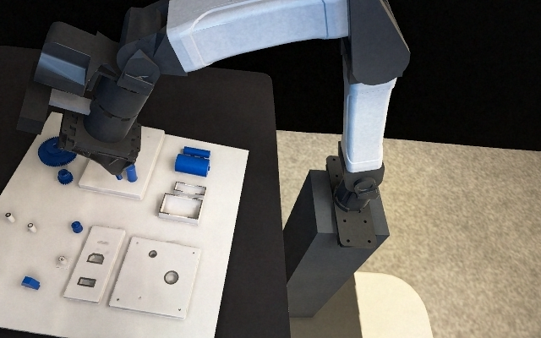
### 36 cm — is the large blue cylinder near (201, 164) closer than that to the camera?
Nope.

### 470 cm — is the spot at (445, 168) closer than that to the camera?
Yep.

### 100 cm — is the thin blue rod near (187, 150) closer than that to the camera?
Yep.

### 50 cm — is the spot at (238, 275) closer than that to the camera?
Nope.

### 30 cm — is the spot at (56, 295) closer than that to the camera?
Nope.

### 20 cm — is the spot at (352, 35) closer than that to the camera?
Nope.

